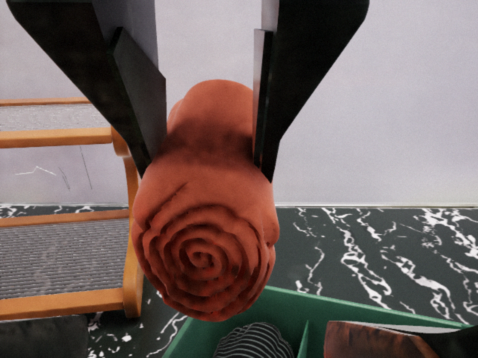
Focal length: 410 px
> In the approach direction, what's the distance between the fingertips and the point at (x=33, y=33), in centimetres? A rough figure will do. Answer in a sentence.
For the fingertips to be even with the point at (x=33, y=33), the arm must advance 2 centimeters.
> How far is the orange rolled cloth at pixel (x=219, y=245) from the end effector fingertips, in centimetres? A rough figure will do. Answer in a sentence.
Measured from the fingertips, the orange rolled cloth at pixel (x=219, y=245) is 2 centimeters away.
> In the wrist camera image, what side-to-side and up-down translation aligns the tool tip with the point at (x=243, y=115), in centimetres? A rough figure will do. Answer in a sentence.
The sideways and vertical offset from the gripper's axis to the point at (x=243, y=115) is 1 centimeter right and 3 centimeters up.
> What lateral and vertical jog brings the TCP onto the line toward the point at (x=33, y=33), in centimetres? A rough figure will do. Answer in a sentence.
To point right at the point at (x=33, y=33), I need to shift 4 centimeters left and 7 centimeters up.
> Advance the TCP 10 centimeters along its approach direction: would it remain short of the point at (x=243, y=115)? (Y/N)
N
